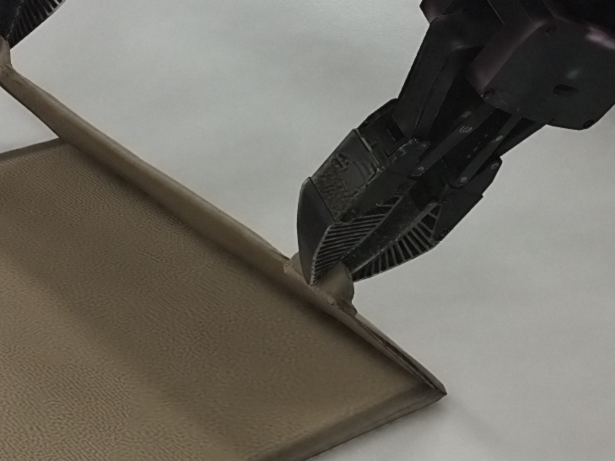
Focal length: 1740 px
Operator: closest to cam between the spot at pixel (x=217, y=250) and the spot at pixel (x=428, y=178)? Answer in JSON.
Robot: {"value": "spot at pixel (x=428, y=178)"}
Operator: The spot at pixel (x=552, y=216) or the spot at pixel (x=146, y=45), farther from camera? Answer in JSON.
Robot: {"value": "spot at pixel (x=146, y=45)"}
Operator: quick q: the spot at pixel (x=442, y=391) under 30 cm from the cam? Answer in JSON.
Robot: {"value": false}
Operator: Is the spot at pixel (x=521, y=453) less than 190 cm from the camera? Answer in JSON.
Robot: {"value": true}
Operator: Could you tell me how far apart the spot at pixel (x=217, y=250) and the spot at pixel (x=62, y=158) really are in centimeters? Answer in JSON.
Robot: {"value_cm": 14.0}
